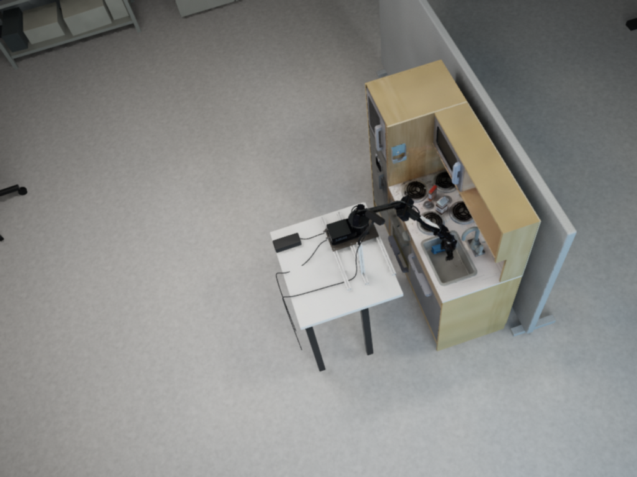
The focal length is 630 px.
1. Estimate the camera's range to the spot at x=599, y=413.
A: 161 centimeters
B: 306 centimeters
B
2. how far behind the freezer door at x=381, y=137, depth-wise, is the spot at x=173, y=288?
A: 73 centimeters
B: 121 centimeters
A
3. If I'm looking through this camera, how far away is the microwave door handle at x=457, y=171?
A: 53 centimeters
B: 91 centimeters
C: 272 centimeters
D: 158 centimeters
C
